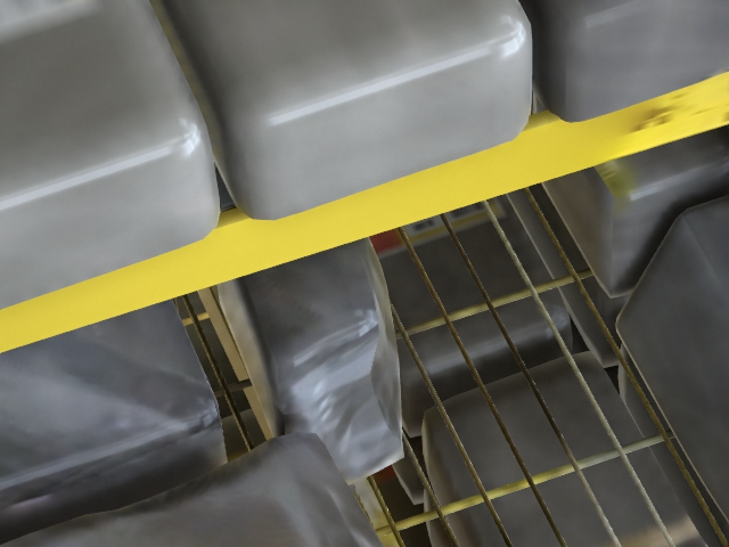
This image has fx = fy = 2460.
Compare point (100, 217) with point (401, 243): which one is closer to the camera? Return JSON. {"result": "point (100, 217)"}
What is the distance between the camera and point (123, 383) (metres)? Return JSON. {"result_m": 1.135}
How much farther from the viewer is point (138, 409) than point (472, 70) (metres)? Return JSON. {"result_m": 0.184}
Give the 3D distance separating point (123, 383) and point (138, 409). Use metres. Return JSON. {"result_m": 0.016}
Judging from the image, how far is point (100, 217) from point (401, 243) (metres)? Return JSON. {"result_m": 0.529}
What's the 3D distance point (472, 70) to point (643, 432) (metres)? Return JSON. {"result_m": 0.517}
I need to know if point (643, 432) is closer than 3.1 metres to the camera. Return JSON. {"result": true}
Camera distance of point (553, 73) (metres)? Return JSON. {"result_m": 0.974}
